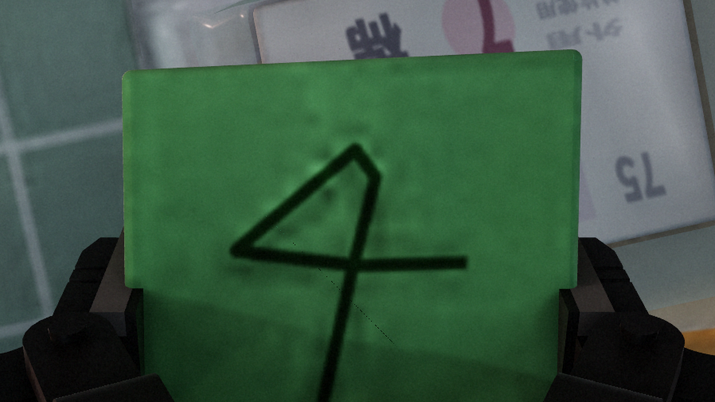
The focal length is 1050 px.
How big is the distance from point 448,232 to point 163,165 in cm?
4.3

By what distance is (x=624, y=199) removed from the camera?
253 mm

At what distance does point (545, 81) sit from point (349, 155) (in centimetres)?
3.0

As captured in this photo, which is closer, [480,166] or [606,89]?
[480,166]

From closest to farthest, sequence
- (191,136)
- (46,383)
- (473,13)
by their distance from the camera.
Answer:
(46,383)
(191,136)
(473,13)

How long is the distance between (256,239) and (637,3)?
135 mm

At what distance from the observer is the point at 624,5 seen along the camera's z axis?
0.814 feet

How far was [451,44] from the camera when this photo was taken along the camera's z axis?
0.810ft

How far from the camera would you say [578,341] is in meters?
0.151

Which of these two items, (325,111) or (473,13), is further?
(473,13)

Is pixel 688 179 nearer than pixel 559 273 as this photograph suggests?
No

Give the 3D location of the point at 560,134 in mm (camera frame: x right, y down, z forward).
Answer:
(30, -10, 153)

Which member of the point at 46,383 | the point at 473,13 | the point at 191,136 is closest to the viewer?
the point at 46,383

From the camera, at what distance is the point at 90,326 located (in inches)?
5.61

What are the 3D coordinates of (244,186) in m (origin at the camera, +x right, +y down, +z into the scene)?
(-0.017, -0.002, 0.153)

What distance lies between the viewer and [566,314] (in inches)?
5.96

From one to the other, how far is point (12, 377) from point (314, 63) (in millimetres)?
60

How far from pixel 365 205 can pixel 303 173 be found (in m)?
0.010

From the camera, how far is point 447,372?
15.7 cm

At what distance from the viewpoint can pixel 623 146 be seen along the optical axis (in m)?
0.252

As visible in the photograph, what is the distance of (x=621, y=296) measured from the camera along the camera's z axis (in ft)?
0.532

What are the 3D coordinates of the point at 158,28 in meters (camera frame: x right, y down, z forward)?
(-0.051, -0.044, 0.264)

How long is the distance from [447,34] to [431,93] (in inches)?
3.87
